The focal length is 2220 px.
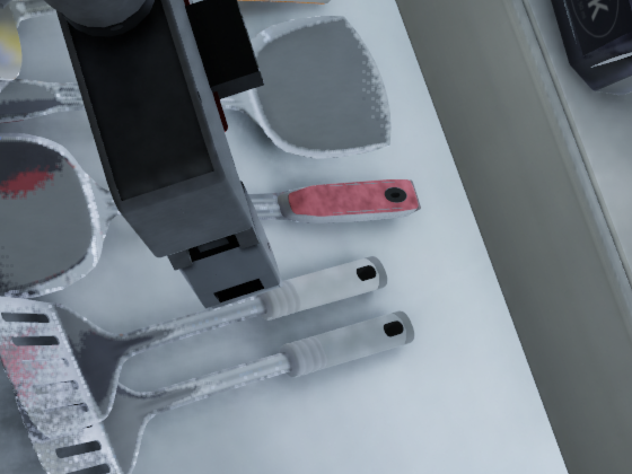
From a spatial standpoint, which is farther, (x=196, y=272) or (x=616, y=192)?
(x=196, y=272)

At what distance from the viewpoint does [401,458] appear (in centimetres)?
129.0

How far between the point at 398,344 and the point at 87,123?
23.4 cm

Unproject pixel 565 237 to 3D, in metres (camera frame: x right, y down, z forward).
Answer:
(0.088, 0.000, 0.782)

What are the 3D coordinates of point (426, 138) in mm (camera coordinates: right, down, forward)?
(70, -63, 1421)

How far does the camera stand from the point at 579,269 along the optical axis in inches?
30.67

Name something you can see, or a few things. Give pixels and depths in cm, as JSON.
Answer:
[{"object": "slotted turner", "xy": [90, 347], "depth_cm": 115.3}, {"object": "solid spatula", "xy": [5, 217], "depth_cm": 113.8}]

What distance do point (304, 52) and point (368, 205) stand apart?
102 millimetres

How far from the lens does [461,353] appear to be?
53.64 inches

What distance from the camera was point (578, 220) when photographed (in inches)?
30.62

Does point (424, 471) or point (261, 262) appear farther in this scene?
point (424, 471)

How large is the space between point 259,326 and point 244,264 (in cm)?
20.0

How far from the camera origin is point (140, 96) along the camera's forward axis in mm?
878

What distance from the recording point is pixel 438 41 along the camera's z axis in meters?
0.815

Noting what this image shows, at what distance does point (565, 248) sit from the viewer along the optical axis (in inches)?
30.80

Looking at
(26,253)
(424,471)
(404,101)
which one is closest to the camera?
(26,253)

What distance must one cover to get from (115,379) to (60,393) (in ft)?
0.166

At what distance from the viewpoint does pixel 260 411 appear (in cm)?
122.8
